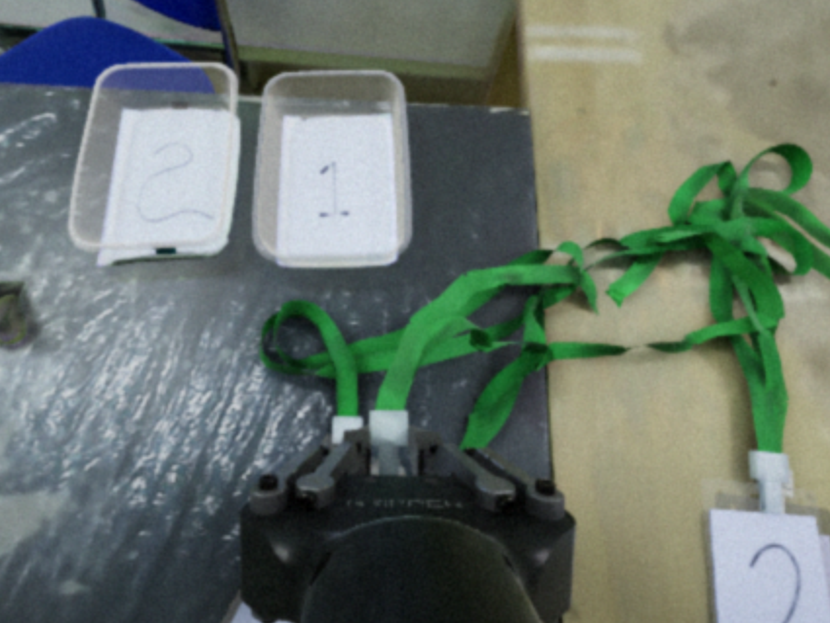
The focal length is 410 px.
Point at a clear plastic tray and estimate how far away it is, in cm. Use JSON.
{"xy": [168, 192], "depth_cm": 34.6}
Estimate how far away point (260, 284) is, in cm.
32.5
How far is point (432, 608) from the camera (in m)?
0.061
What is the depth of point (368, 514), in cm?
11.2
